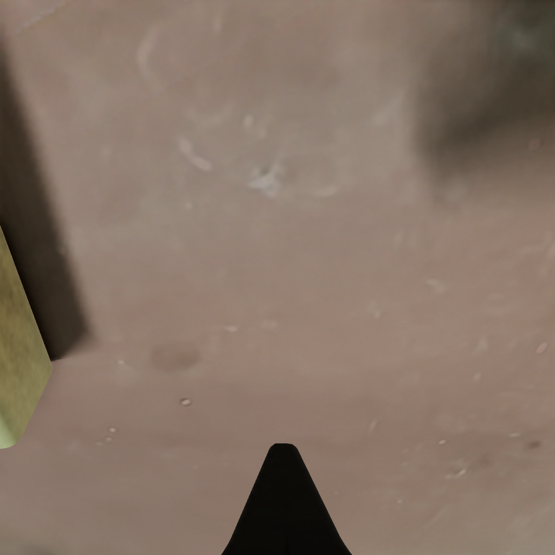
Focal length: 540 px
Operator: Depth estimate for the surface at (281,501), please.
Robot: Approx. 8.1 cm.
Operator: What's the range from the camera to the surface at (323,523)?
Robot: Approx. 7.5 cm.
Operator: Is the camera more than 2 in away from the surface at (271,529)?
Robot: Yes.
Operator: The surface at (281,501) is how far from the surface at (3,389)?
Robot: Approx. 11.6 cm.
